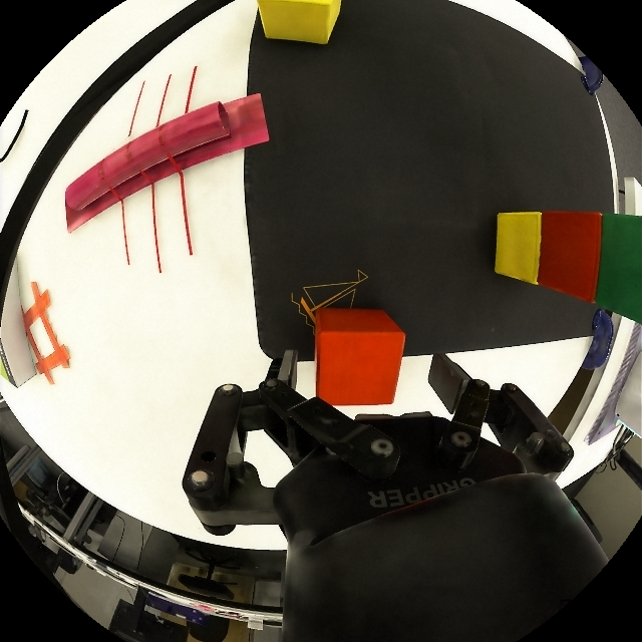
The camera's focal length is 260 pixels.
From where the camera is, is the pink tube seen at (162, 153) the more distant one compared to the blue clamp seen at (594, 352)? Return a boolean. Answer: false
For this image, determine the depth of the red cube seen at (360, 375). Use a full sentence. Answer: Along the camera's viewing axis, the red cube seen at (360, 375) is 146mm out.
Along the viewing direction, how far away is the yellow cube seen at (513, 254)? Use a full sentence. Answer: From where the picture was taken, the yellow cube seen at (513, 254) is about 150mm away.
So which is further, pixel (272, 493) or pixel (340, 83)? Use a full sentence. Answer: When pixel (272, 493) and pixel (340, 83) are compared by camera distance, the farther is pixel (340, 83).
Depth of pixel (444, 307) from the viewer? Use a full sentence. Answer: The estimated depth of pixel (444, 307) from the camera is 188mm.
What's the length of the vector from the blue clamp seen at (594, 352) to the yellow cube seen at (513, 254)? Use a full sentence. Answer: The actual distance between the blue clamp seen at (594, 352) and the yellow cube seen at (513, 254) is close to 254mm.
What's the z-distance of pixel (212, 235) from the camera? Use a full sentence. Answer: The z-distance from the camera to pixel (212, 235) is 168mm.
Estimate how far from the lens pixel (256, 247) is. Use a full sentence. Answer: The distance between the lens and pixel (256, 247) is 170mm.
